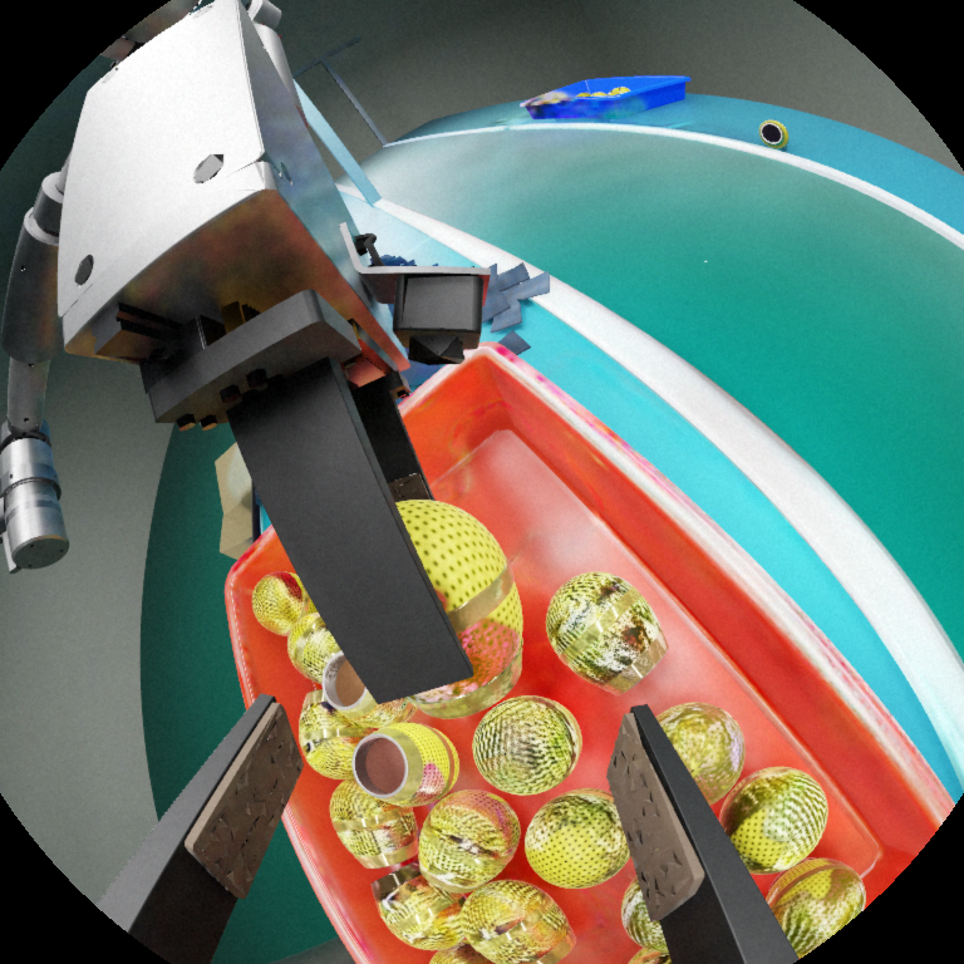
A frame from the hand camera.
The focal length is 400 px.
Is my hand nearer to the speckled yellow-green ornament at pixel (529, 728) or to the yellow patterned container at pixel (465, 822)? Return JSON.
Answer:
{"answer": "speckled yellow-green ornament"}
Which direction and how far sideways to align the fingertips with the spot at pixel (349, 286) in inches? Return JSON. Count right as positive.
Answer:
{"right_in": -0.8}
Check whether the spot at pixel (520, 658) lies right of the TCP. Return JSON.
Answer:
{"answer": true}
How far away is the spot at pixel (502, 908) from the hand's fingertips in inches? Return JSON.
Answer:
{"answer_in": 6.3}
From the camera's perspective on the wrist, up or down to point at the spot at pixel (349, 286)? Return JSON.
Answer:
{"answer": "up"}
